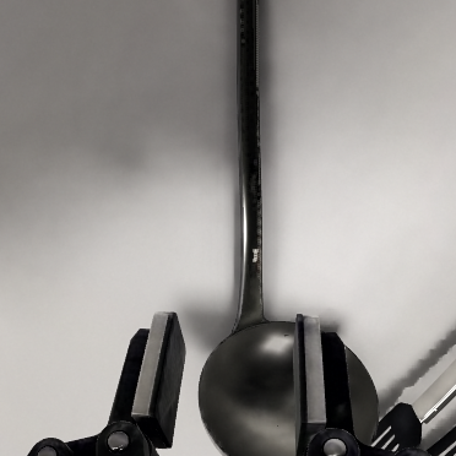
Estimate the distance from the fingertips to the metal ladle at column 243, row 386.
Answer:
Approximately 104 millimetres
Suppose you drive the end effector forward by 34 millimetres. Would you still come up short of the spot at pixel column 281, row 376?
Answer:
Yes
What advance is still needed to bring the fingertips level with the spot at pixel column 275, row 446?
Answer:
Approximately 7 millimetres
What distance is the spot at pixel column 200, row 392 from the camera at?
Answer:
Approximately 186 millimetres
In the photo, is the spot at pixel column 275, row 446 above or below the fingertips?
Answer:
Below
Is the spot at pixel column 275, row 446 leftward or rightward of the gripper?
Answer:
Right
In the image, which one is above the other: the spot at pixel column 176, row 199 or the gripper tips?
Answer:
The spot at pixel column 176, row 199
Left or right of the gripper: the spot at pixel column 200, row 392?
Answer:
Left
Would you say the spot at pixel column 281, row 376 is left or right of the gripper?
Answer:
Right
